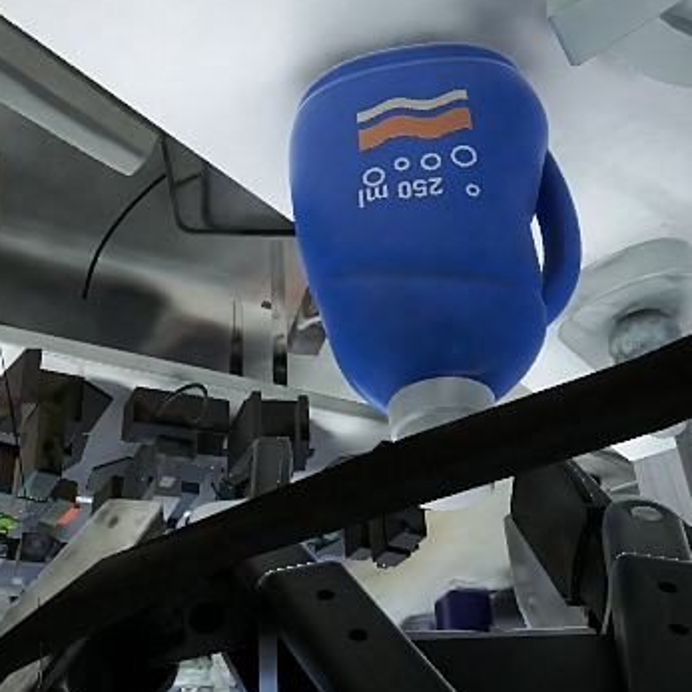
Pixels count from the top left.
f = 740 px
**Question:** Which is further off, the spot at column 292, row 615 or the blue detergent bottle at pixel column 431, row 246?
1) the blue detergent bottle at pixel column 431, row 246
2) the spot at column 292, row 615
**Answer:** 1

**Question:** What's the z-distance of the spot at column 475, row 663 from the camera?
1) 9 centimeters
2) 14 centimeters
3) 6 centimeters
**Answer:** 1

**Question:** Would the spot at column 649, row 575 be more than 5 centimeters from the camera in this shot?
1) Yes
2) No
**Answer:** 1

